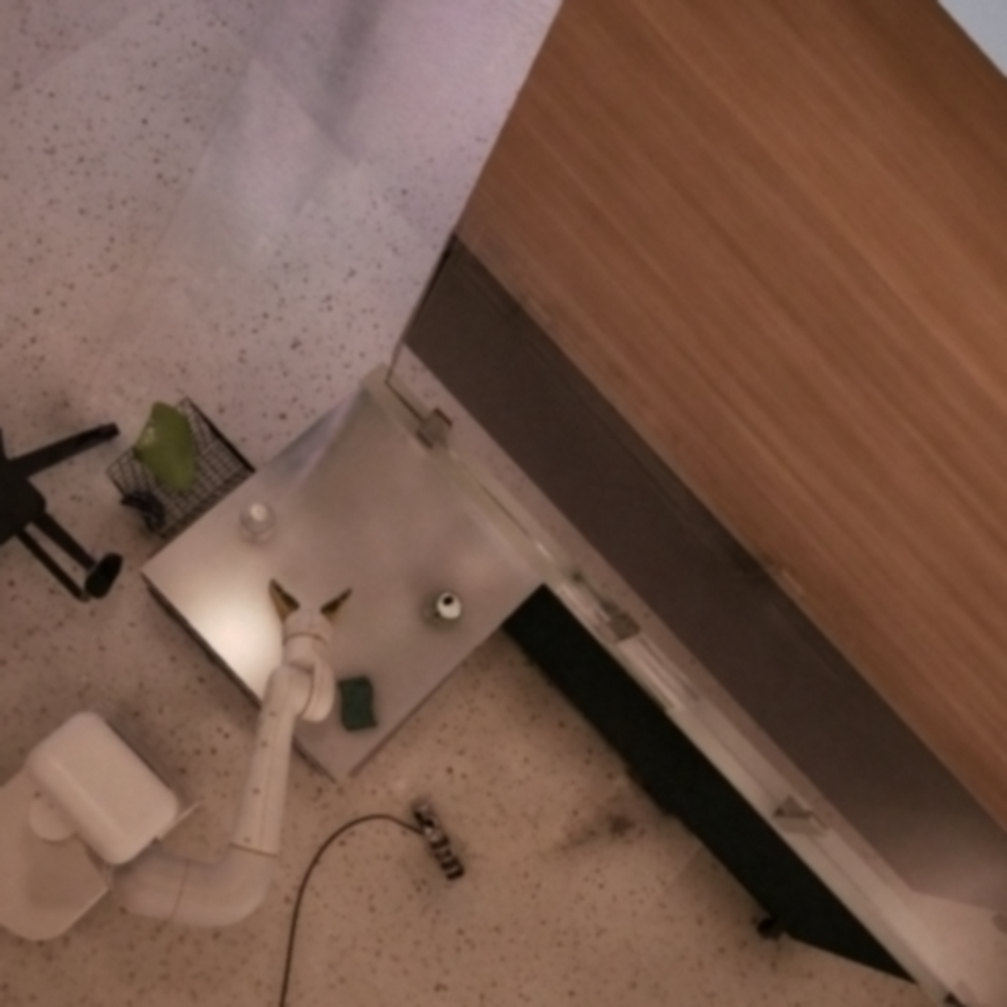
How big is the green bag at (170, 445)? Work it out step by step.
True size ≈ 18.3 cm
Edge pixels: (157, 476), (184, 417)
Apparent size = √((184 - 157)² + (476 - 417)²) = 65 px
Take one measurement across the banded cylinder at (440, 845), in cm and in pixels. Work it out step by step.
True size ≈ 23.4 cm
Edge pixels: (417, 802), (457, 877)
Apparent size = √((457 - 417)² + (877 - 802)²) = 85 px
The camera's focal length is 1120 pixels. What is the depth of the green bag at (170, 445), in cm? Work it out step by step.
Depth = focal length × true size / apparent size = 1120 × 18.3 / 65 = 315.3 cm
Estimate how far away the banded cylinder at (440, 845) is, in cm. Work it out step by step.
Depth = focal length × true size / apparent size = 1120 × 23.4 / 85 = 308.3 cm
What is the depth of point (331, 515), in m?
2.40
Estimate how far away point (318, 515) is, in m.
2.40
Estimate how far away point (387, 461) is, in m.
2.46
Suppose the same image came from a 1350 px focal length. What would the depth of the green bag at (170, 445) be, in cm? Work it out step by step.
Depth = focal length × true size / apparent size = 1350 × 18.3 / 65 = 380.1 cm
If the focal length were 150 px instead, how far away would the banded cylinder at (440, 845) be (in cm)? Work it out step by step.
Depth = focal length × true size / apparent size = 150 × 23.4 / 85 = 41.3 cm
